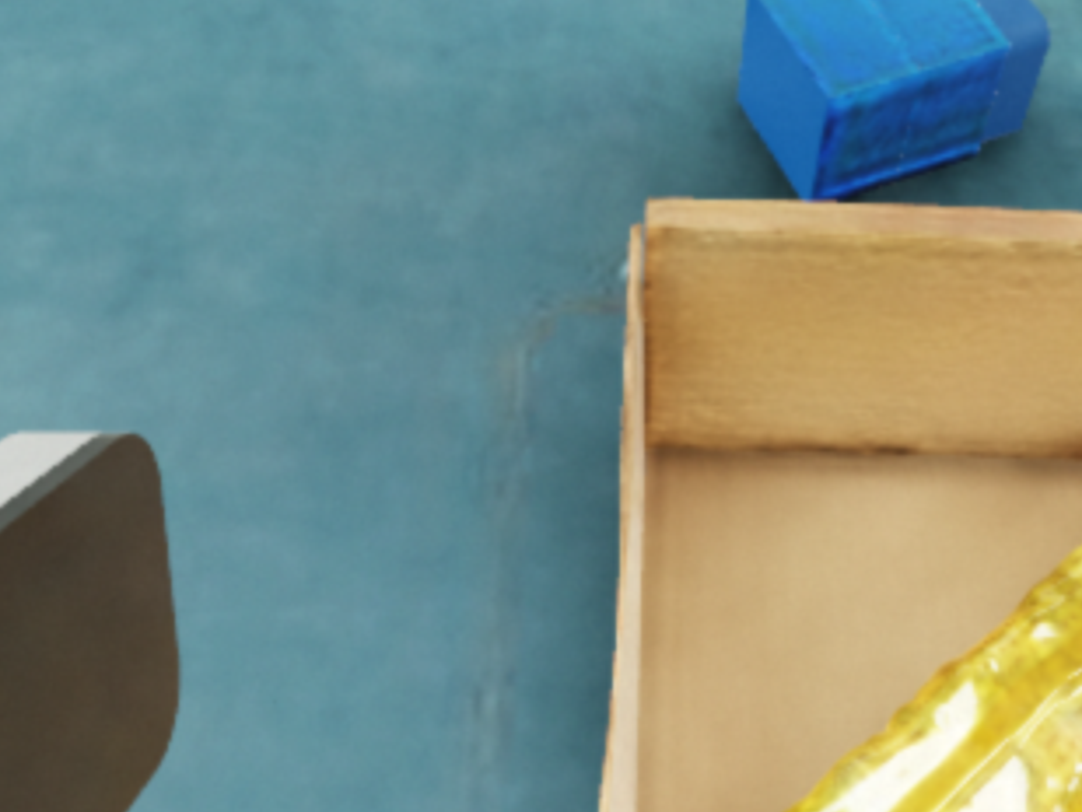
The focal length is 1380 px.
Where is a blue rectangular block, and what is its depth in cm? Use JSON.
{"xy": [908, 54], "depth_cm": 48.4}
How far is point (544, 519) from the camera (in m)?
0.44
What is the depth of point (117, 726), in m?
0.08
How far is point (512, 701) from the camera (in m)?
0.40
